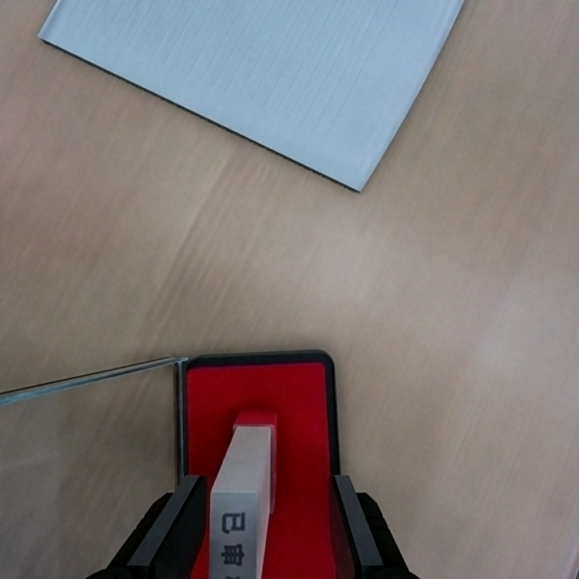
Seen from the camera, the rectangular stamp at 238,541 lies at a depth of 8 cm.
The z-distance from the camera to the point at 262,126 is 16 cm.
The point at 271,275 appears at a camera distance of 16 cm.
The image puts the point at 0,350 at a depth of 15 cm.
The distance from the camera to the point at 4,181 comes out to 16 cm.
The camera sees the point at 321,429 at a depth of 14 cm.
The distance of the rectangular stamp at 238,541 from the point at 0,350 is about 17 cm.
